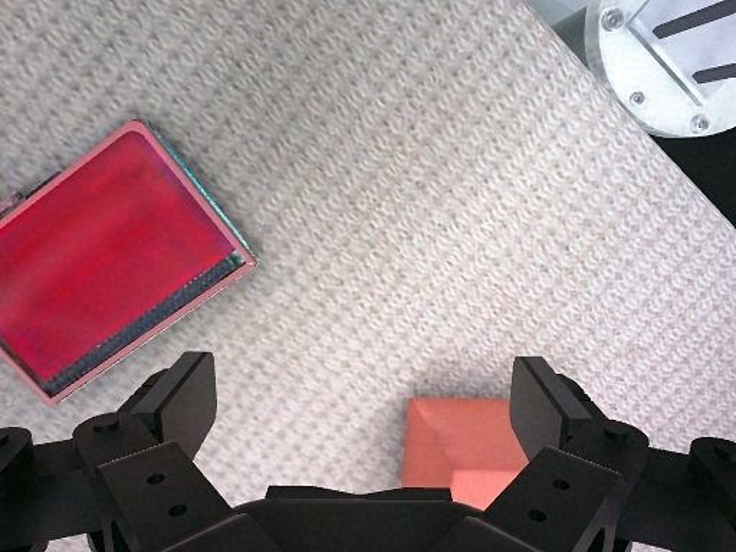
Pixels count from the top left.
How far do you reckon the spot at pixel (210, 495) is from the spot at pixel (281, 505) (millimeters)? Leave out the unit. 12
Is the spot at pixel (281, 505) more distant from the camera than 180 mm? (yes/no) no
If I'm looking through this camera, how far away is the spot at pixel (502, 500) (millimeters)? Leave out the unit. 74
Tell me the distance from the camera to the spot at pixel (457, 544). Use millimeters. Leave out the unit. 63
